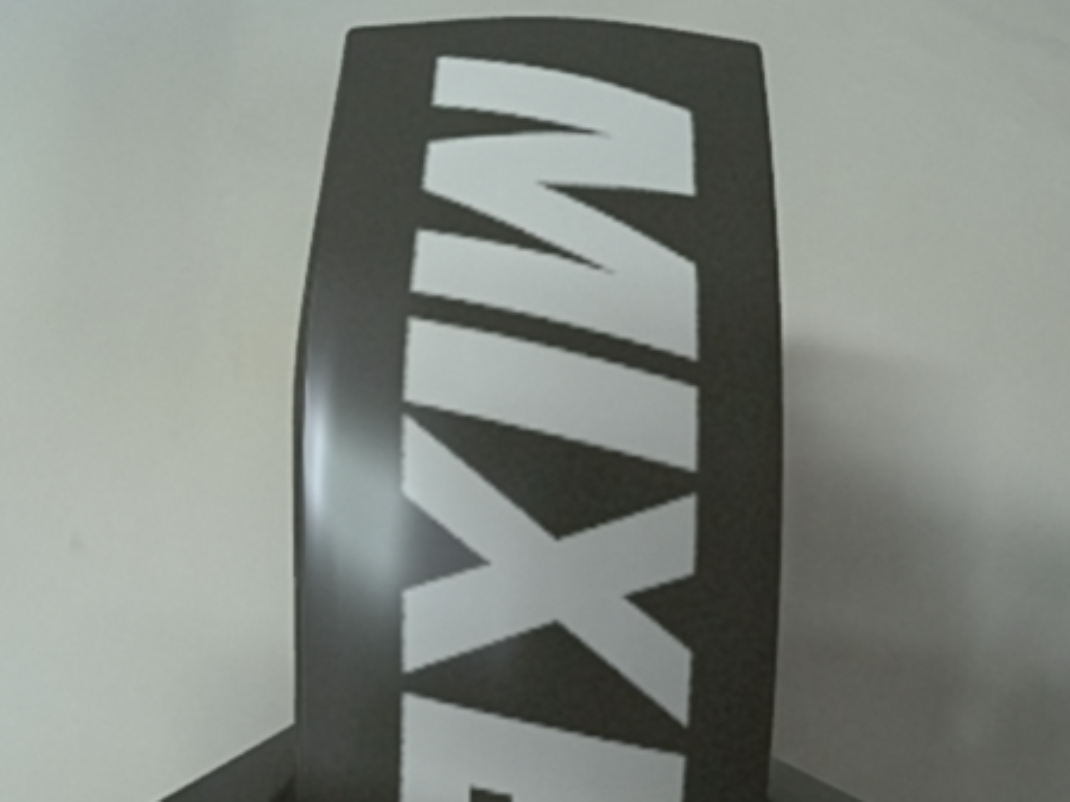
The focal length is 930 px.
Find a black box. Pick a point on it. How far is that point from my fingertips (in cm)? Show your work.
Where the fingertips would meet: pixel (503, 770), depth: about 10.8 cm
Black box: pixel (602, 597), depth: about 7.4 cm
Forward = object depth - fingertip depth = 7.4 - 10.8 = -3.4 cm
Right of the fingertips: about 0.6 cm
Down from the fingertips: about -2.4 cm
Total distance = sqrt(forward^2 + right^2 + down^2) = sqrt((-3.4)^2 + 0.6^2 + (-2.4)^2) = 4.2 cm
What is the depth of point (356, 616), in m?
0.07
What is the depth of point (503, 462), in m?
0.07
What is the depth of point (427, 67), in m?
0.08
